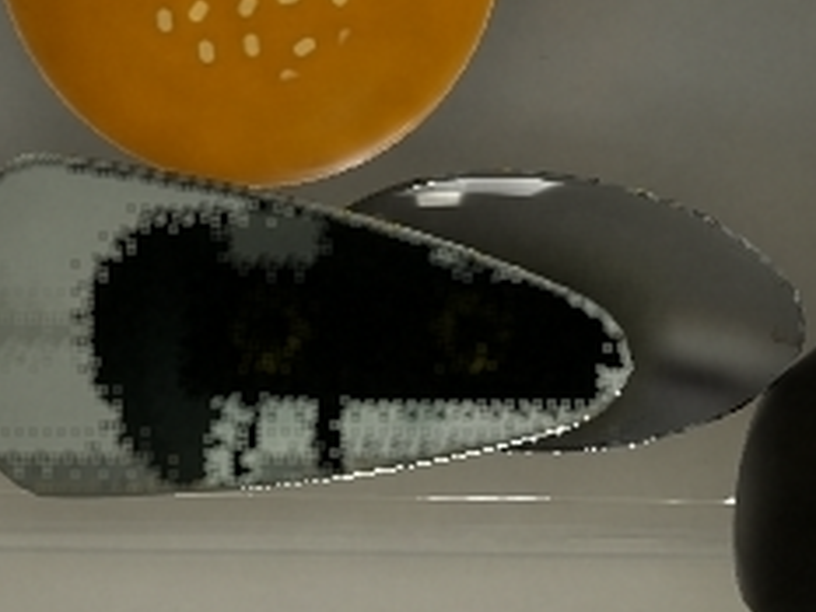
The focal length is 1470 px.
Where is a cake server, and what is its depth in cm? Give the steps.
Pixel: (239, 299)
Edge pixels: (21, 489), (76, 157)
Apparent size = √((76 - 21)² + (489 - 157)²) = 337 px
True size ≈ 4.7 cm
Distance from the camera = focal length · true size / apparent size = 1470 · 4.7 / 337 = 20.5 cm
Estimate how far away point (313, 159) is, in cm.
18.5
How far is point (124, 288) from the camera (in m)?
0.193
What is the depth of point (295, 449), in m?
0.201
